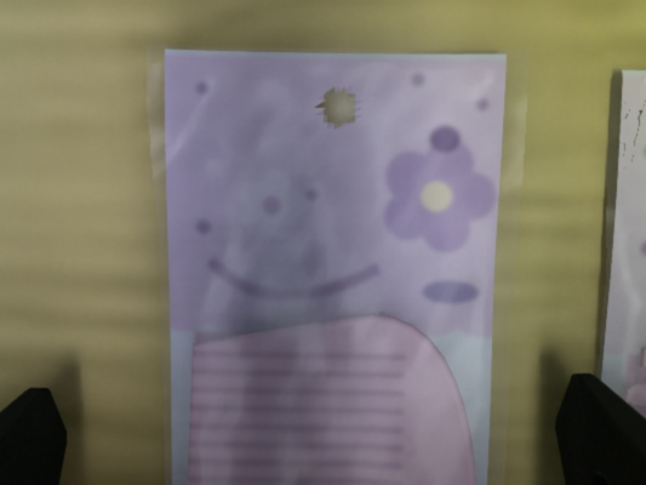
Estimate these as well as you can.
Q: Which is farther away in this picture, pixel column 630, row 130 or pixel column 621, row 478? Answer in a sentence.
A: Depth comparison of pixel column 630, row 130 and pixel column 621, row 478: the farther is pixel column 630, row 130.
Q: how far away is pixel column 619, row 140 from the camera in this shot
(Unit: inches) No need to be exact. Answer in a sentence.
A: The picture puts pixel column 619, row 140 at a depth of 4 inches.
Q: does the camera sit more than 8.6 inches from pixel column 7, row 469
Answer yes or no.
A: No.
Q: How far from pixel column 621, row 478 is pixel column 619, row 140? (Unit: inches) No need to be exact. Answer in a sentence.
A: As the crow flies, pixel column 619, row 140 to pixel column 621, row 478 is 2 inches.
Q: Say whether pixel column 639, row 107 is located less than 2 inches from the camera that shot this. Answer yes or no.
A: No.
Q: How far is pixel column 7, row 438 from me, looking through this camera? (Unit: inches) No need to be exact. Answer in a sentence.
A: Relative to the camera, pixel column 7, row 438 sits at a depth of 4 inches.
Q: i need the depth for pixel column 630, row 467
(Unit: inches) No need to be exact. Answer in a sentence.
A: The estimated depth of pixel column 630, row 467 from the camera is 3 inches.
